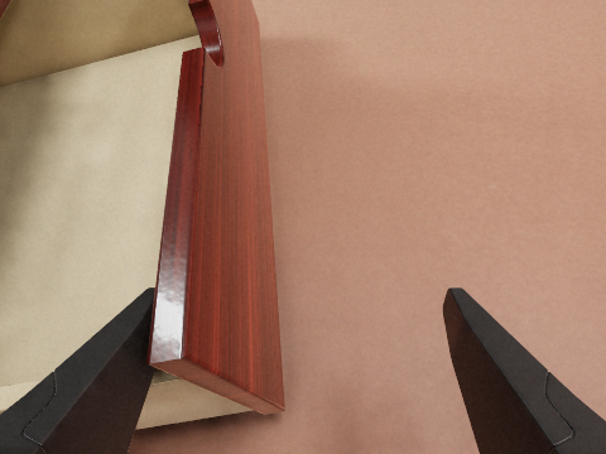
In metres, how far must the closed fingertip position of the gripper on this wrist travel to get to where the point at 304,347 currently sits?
0.094

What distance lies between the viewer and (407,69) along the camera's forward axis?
0.303 metres

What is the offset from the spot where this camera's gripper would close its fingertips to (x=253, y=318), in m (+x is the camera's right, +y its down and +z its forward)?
(-0.021, 0.015, 0.040)

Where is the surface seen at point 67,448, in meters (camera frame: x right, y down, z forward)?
(-0.048, 0.045, 0.083)

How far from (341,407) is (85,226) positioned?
0.631ft

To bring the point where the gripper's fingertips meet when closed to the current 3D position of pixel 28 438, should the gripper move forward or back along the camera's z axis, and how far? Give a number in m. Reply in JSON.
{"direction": "back", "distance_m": 0.046}

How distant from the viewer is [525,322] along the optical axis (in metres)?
0.190

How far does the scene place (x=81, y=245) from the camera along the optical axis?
0.828 feet

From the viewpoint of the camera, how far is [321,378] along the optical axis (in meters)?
0.198

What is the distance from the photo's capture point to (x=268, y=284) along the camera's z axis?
0.199 m

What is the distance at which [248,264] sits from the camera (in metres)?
0.172

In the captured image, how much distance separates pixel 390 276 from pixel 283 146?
0.417 ft

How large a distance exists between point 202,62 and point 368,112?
14.8 cm

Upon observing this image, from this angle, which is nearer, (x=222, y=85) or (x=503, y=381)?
(x=503, y=381)

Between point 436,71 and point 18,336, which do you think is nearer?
point 18,336

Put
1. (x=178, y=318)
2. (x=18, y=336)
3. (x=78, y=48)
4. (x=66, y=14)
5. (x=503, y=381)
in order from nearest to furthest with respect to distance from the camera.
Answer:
1. (x=503, y=381)
2. (x=178, y=318)
3. (x=18, y=336)
4. (x=66, y=14)
5. (x=78, y=48)

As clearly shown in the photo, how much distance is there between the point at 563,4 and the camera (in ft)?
0.994

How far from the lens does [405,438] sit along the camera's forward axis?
176mm

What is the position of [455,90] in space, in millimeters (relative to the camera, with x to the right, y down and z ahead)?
(109, -97, 281)

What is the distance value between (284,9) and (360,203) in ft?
0.805

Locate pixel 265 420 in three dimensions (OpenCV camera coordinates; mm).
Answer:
(-18, 94, 194)

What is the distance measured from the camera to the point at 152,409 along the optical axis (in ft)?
0.513

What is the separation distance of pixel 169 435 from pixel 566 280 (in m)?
0.212

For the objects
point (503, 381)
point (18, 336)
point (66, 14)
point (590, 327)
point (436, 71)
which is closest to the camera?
point (503, 381)

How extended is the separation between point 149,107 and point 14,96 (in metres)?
0.150

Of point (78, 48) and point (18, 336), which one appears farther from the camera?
point (78, 48)

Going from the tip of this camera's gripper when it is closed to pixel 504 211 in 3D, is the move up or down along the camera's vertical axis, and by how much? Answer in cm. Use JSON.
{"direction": "up", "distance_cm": 3.1}
